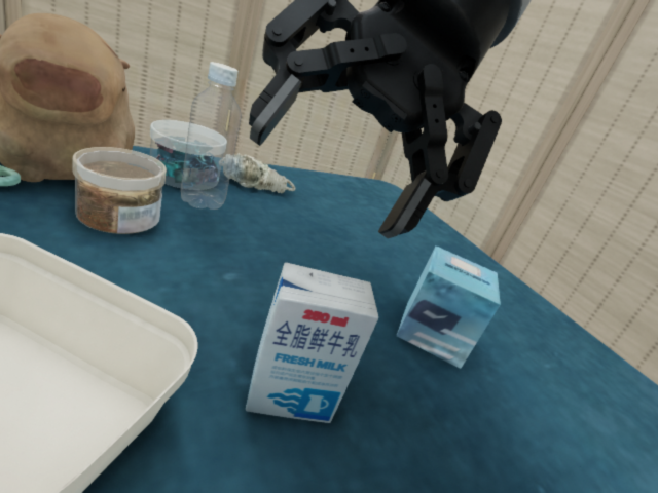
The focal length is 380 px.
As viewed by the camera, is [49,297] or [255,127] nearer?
[255,127]

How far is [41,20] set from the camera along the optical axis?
386 mm

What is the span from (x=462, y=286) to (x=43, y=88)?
16.94 inches

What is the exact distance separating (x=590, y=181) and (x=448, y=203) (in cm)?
36.2

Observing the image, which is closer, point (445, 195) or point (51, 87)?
point (445, 195)

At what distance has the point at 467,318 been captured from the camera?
0.36m

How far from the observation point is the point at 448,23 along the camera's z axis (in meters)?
0.21

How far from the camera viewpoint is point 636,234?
0.72 meters

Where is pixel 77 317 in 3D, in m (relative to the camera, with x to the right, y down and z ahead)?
(-0.169, 0.048, 0.268)

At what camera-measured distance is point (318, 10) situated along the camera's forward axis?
0.21 m

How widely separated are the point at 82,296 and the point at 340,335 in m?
0.17

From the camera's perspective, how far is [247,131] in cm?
112.6

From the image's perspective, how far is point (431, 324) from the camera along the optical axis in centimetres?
37.7

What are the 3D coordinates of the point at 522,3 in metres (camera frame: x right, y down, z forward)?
(0.120, -0.150, 0.232)

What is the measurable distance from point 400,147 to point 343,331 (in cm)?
105.2

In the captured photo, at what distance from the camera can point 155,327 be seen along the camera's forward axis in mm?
258

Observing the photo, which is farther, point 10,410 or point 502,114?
point 502,114
